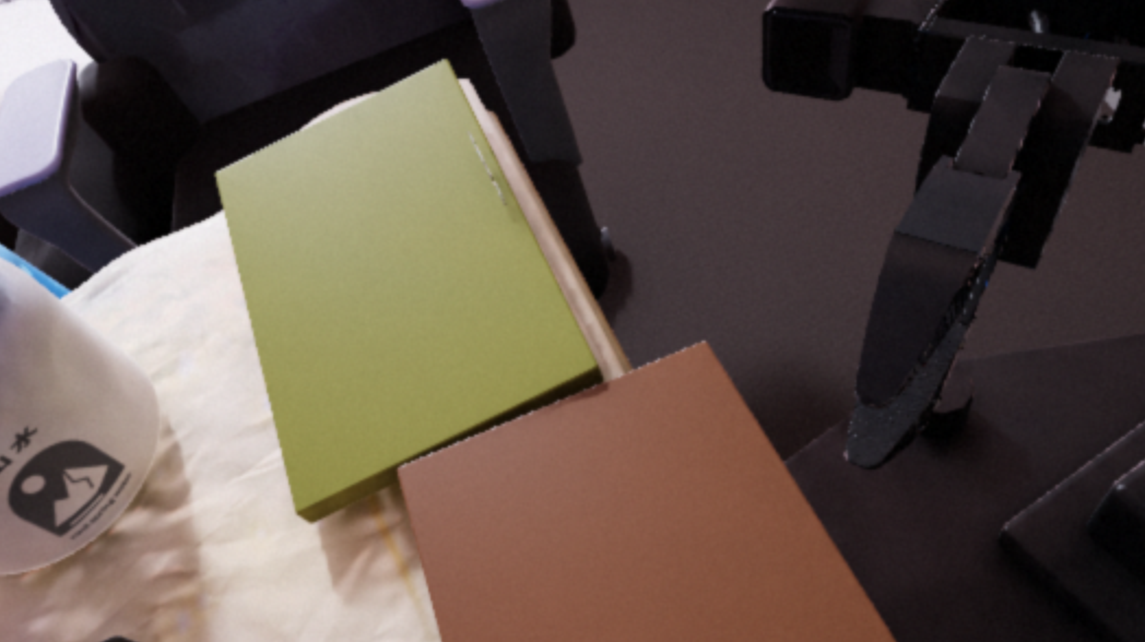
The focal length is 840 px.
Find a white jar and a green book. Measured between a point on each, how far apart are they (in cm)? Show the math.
White jar: at (42, 450), depth ≈ 31.1 cm
Green book: at (446, 308), depth ≈ 34.7 cm
Gap in the image plane ≈ 15.6 cm
Depth gap = 34.7 - 31.1 = 3.6 cm
Straight-line distance = √(gap in the image plane² + depth gap²) = √(15.6² + 3.6²) = 16.0 cm
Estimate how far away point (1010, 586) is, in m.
0.678
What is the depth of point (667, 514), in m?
0.280
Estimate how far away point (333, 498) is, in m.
0.319
